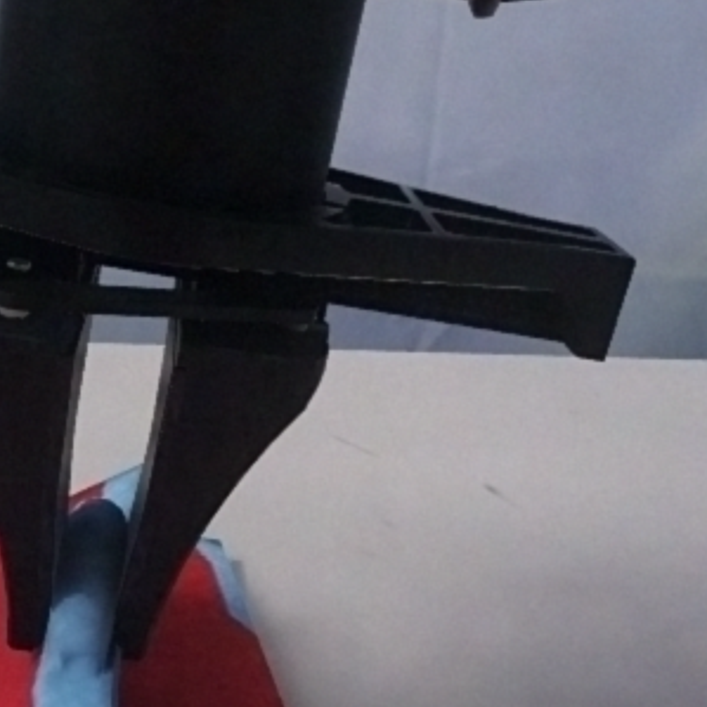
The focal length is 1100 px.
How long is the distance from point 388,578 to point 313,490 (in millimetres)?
66

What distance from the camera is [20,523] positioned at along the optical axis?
18.5 cm

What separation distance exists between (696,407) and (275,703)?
1.201ft

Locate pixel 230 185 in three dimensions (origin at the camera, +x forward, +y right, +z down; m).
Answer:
(0.158, -0.018, -0.024)

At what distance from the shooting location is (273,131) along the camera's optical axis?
0.520 ft

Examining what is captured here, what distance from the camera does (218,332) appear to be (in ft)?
0.56

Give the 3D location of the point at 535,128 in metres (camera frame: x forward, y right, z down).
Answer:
(0.702, 0.114, -0.142)

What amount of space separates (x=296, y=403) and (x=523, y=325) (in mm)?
48

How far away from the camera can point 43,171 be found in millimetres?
156

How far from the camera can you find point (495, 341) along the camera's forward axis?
0.74 m

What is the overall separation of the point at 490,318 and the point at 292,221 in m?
0.05

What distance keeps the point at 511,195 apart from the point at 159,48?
58.1 centimetres

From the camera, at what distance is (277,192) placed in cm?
16.4

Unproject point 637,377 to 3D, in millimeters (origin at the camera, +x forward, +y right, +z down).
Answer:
(611, 152, 12)

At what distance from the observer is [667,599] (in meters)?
0.36

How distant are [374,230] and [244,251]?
0.85 inches

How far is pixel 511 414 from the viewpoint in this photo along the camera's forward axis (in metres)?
0.52

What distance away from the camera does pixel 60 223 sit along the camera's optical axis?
15.2 centimetres
